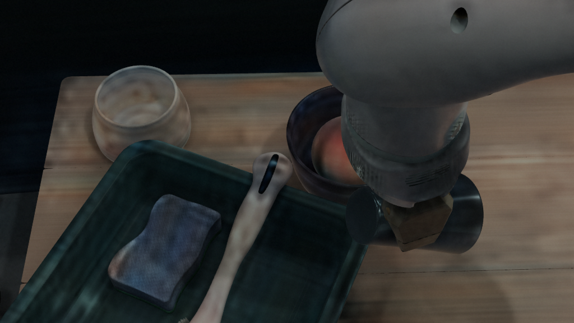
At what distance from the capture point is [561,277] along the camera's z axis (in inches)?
30.99

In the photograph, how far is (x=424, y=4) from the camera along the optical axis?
0.35 meters

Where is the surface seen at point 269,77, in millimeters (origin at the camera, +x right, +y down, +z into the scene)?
(-23, -107, 955)

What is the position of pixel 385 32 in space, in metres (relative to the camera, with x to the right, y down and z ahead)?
(0.047, -0.062, 0.361)

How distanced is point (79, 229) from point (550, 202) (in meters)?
0.51

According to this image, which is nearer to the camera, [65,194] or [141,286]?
[141,286]

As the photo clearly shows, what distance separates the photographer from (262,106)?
3.037 feet

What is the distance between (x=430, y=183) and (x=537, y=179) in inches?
15.69

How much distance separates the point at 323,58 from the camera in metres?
0.39

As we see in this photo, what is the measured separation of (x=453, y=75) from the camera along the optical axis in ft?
1.18

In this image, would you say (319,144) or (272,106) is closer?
(319,144)

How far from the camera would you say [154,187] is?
32.81 inches

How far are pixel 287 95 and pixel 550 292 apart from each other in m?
0.38

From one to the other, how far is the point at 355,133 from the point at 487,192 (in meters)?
0.40

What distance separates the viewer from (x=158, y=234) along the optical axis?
77.2cm

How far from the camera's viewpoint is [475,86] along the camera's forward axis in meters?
0.36
